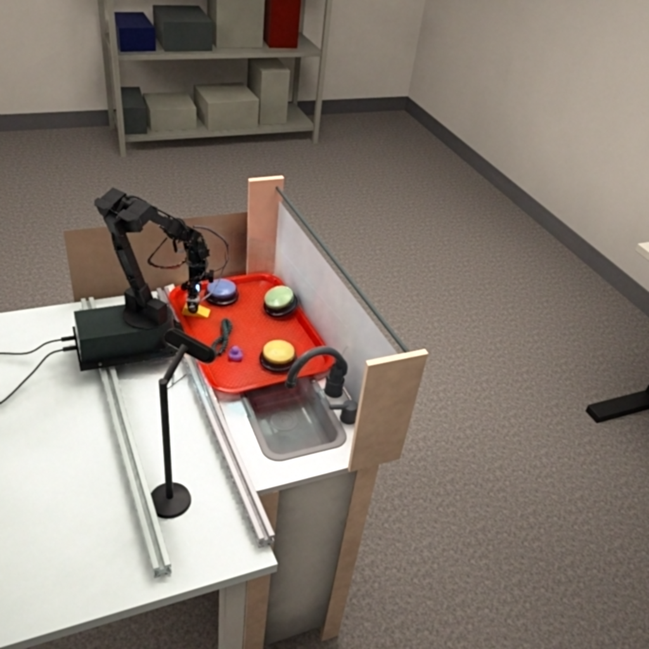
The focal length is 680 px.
Prompt: In terms of distance to the camera, which is greater: the tap handle near column 345, row 417 or the green button near column 281, row 307? Use a full sentence.
Response: When the tap handle near column 345, row 417 and the green button near column 281, row 307 are compared by camera distance, the farther is the green button.

Prompt: Report the depth value at the yellow button near column 272, row 352. Use a full sentence.
Response: The yellow button near column 272, row 352 lies at roughly 154 centimetres from the camera.

Prompt: Which one is more in the foreground, pixel column 214, row 214 or pixel column 125, row 411? Use a full sentence.
Response: Between pixel column 125, row 411 and pixel column 214, row 214, the nearer to the camera turns out to be pixel column 125, row 411.

Prompt: how far away is pixel column 379, row 342 from the camera in this shot
Use a full sentence.
Response: The estimated depth of pixel column 379, row 342 from the camera is 136 centimetres.

